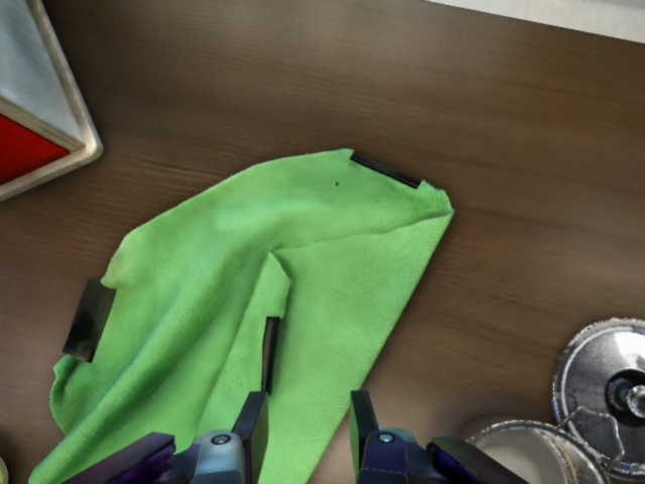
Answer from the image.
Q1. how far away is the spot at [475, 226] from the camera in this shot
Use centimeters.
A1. roughly 25.0 cm

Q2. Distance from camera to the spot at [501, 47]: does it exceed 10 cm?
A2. yes

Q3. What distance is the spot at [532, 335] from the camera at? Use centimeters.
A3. roughly 24.1 cm

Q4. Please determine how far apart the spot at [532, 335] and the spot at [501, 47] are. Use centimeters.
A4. roughly 20.3 cm

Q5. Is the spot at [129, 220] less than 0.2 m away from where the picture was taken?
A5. no

